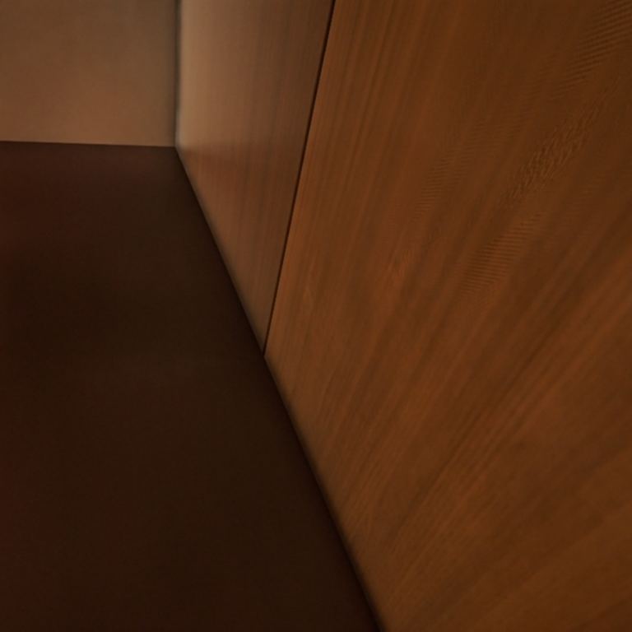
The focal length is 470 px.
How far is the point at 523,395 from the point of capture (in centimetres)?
17.3

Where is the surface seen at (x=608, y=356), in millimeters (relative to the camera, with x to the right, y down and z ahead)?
(88, 12, 142)

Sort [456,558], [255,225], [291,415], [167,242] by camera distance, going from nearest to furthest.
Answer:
1. [456,558]
2. [291,415]
3. [255,225]
4. [167,242]

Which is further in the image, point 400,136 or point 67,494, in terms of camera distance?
point 67,494

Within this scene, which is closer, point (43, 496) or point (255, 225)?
point (43, 496)

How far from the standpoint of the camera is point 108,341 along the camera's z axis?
1.367ft

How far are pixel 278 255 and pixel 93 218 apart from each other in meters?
0.285

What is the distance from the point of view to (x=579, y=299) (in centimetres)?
14.9

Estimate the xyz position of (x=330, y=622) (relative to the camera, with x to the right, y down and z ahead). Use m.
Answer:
(0.009, 0.188, 0.290)

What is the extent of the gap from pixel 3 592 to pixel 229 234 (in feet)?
1.164

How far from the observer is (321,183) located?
0.986 ft

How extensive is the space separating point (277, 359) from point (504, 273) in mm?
266

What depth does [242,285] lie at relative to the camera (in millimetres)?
488

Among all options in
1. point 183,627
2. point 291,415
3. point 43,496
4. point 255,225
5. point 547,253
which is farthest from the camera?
point 255,225

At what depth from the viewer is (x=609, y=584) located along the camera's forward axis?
0.151 metres

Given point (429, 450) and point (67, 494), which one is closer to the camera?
point (429, 450)

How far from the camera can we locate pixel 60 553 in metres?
0.288

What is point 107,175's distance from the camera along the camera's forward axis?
62.1 cm

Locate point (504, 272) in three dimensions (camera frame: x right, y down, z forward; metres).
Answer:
(0.070, -0.016, 0.175)

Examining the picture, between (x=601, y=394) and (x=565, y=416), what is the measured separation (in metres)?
0.016

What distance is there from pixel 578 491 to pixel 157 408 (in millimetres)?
306

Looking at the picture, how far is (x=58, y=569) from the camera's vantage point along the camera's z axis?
0.281 metres
